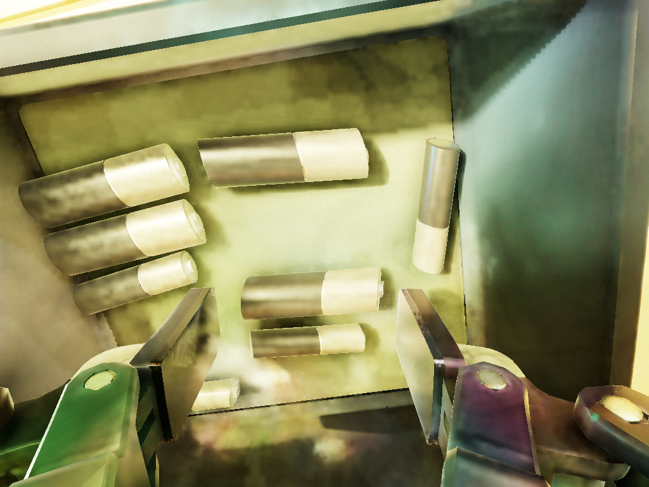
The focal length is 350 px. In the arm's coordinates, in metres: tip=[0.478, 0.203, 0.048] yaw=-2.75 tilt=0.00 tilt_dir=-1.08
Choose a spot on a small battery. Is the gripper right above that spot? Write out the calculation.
Small battery: at (440, 169)
Spot straight below the gripper: (309, 304)
Gap right in the picture: about 0.041 m
Gap up in the picture: about 0.045 m
Picture right, in the arm's axes = (cos(yaw), sin(yaw)) = (cos(-2.75), sin(-2.75)) = (-0.924, -0.382)
Picture up, in the arm's axes = (-sin(yaw), cos(yaw)) = (0.382, -0.924)
Move = gap right * picture right + gap up * picture up = 0.041 * (-0.924, -0.382) + 0.045 * (0.382, -0.924) = (-0.021, -0.057) m
Target = tip + move = (0.478, 0.203) + (-0.021, -0.057) = (0.457, 0.146) m
Length of the move = sqrt((-0.021)^2 + (-0.057)^2) = 0.061 m
Lined up (within 0.02 m)? 0.061 >= 0.02, so no
